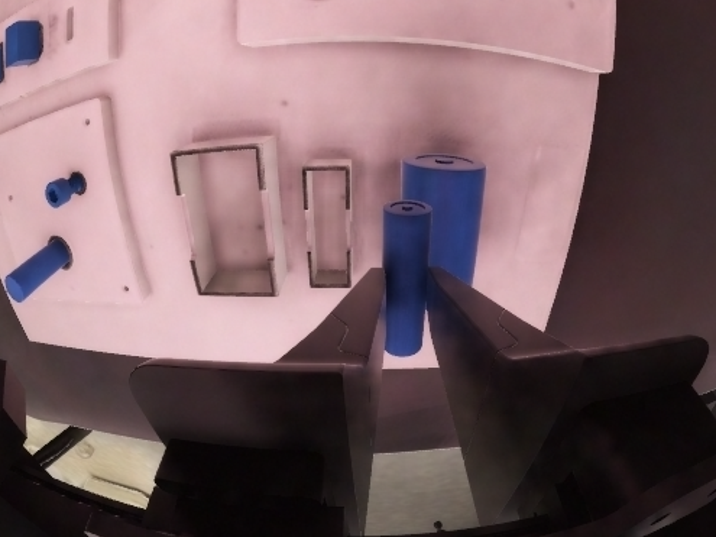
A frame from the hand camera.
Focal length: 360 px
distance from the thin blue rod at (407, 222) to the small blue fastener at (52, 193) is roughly 16 cm
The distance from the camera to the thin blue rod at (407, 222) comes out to 9 cm.
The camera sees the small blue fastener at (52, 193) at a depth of 13 cm.
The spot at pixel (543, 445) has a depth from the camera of 4 cm.
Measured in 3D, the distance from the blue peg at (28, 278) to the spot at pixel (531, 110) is 25 cm.
